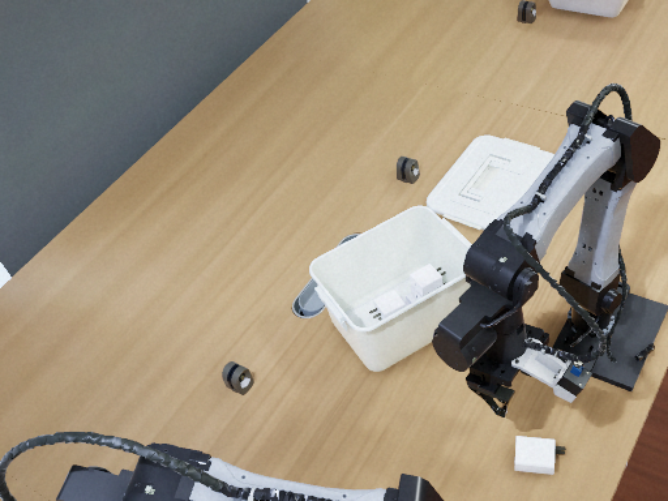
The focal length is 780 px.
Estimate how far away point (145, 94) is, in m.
1.884
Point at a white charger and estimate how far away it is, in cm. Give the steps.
Position in the image: (530, 459)
Opposite edges: (538, 473), (541, 438)
Apparent size = √((541 - 538)² + (473 - 438)²) = 35 px
Actual size ≈ 5.0 cm
Depth = focal length · actual size / apparent size = 780 · 5.0 / 35 = 111.4 cm
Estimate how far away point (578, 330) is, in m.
1.280
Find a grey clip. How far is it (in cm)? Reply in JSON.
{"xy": [232, 381], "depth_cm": 131.8}
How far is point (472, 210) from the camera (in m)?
1.538
